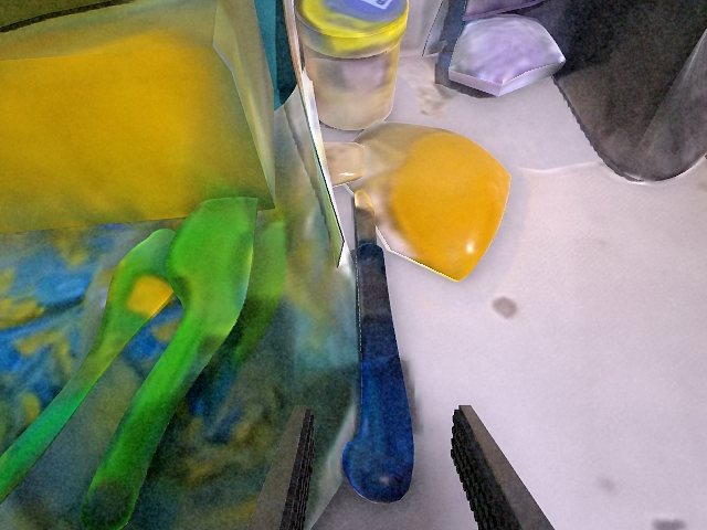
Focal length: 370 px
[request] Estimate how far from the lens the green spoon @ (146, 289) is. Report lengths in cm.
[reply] 22 centimetres
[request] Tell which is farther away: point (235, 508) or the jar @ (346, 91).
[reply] The jar @ (346, 91)
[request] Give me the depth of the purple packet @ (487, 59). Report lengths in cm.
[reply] 28 centimetres
